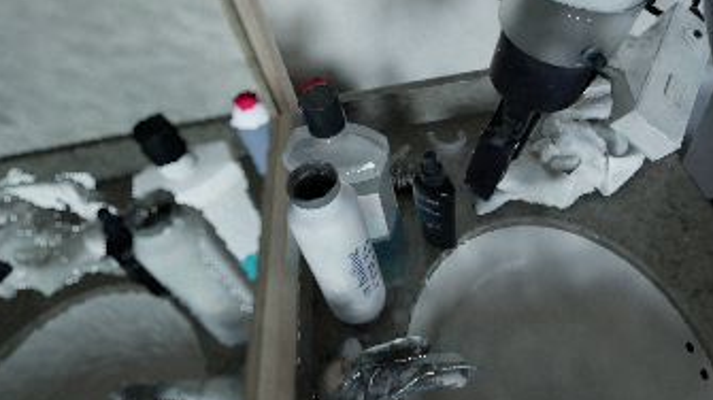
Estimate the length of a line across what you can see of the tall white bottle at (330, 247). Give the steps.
True size ≈ 7.0 cm
Endpoints: (306, 260), (367, 230)
Size in pixels = √((367 - 306)² + (260 - 230)²) = 68 px
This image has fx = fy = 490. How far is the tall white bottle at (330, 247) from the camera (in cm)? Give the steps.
Distance = focal length × true size / size in pixels = 490 × 7.0 / 68 = 50.4 cm
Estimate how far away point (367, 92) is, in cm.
81.3
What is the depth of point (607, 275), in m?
0.684
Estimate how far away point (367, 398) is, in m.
0.517
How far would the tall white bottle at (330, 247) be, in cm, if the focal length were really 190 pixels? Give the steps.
Distance = focal length × true size / size in pixels = 190 × 7.0 / 68 = 19.6 cm
